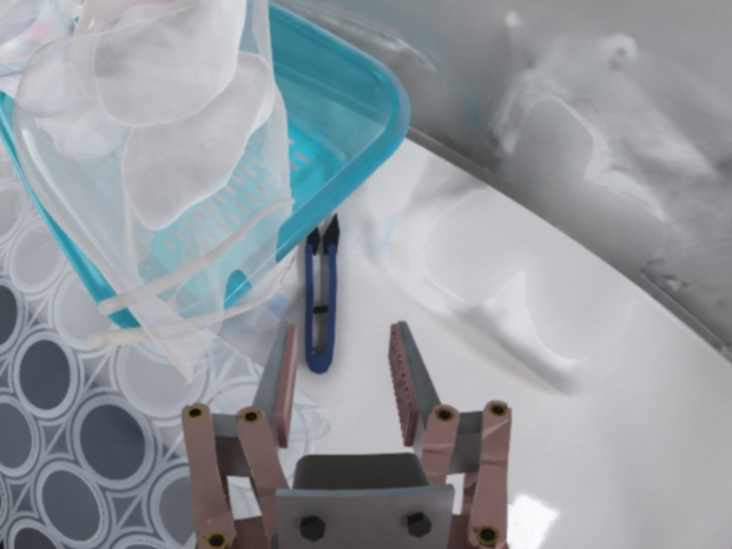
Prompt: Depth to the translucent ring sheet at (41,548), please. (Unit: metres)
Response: 0.179 metres

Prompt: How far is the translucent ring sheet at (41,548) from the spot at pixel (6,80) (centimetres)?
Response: 33.1 centimetres

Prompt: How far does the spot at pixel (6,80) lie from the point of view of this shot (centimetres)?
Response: 17.3 centimetres

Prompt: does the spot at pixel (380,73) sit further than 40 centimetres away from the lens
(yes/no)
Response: no

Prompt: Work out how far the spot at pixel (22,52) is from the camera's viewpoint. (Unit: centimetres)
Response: 16.1 centimetres

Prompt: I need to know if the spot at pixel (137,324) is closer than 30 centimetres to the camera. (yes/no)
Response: yes

